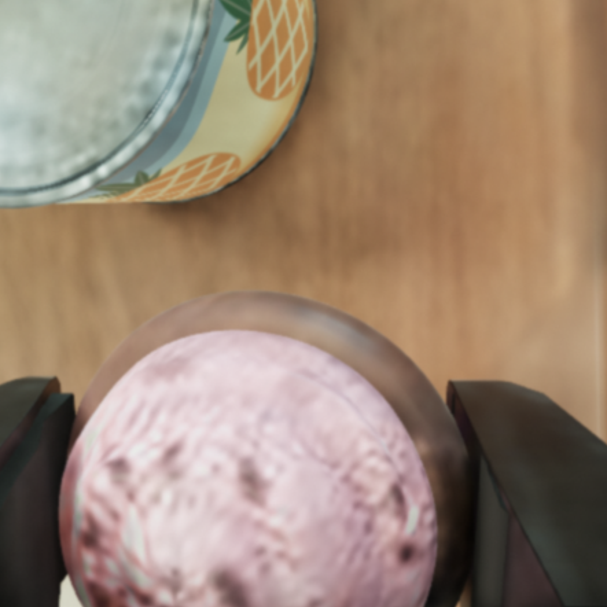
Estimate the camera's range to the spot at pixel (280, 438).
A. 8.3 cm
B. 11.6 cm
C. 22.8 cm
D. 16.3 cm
A
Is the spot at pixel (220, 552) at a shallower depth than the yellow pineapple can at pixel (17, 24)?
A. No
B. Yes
B
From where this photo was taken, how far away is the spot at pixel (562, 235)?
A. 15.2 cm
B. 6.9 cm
A
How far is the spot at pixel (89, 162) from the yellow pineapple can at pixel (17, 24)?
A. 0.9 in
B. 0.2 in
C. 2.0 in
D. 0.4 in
A
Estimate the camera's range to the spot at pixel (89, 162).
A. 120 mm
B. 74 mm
A
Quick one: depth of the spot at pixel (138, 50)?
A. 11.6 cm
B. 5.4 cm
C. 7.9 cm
A
